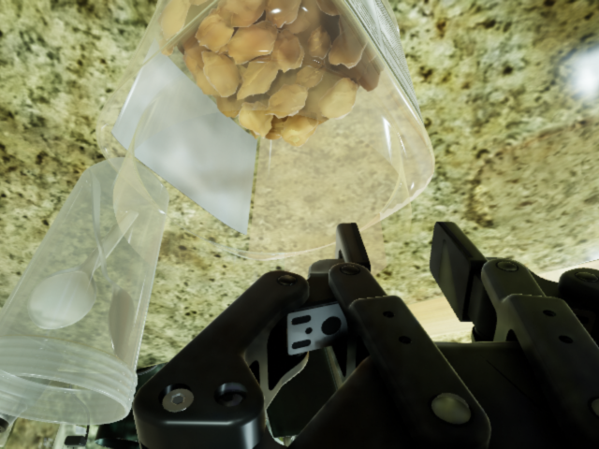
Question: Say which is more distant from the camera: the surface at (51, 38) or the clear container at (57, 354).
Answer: That would be the surface at (51, 38).

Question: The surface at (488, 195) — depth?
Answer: Close to 387 mm.

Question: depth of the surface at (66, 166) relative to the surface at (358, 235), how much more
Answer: I'd say 213 mm.

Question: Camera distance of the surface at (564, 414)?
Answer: 72 mm from the camera.

